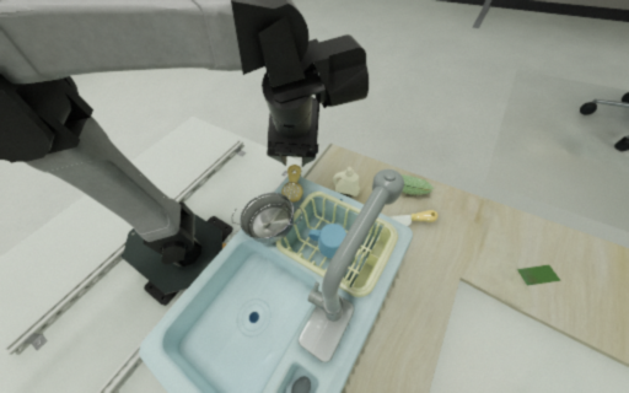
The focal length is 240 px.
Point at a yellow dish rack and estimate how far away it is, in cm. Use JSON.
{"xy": [372, 273], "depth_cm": 38.4}
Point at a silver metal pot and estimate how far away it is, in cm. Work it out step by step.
Position in the image: (275, 221)
Endpoints: (249, 235), (289, 199)
Size in pixels = √((289 − 249)² + (235 − 199)²) = 54 px
Real size ≈ 9.8 cm
Distance from the camera = focal length × real size / size in pixels = 240 × 9.8 / 54 = 43.6 cm
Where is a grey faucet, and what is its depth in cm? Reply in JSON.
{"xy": [328, 328], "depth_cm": 33.5}
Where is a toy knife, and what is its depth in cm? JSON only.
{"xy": [423, 216], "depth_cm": 52.5}
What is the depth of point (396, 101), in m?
2.036
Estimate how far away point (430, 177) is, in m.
1.546
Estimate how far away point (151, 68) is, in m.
0.217
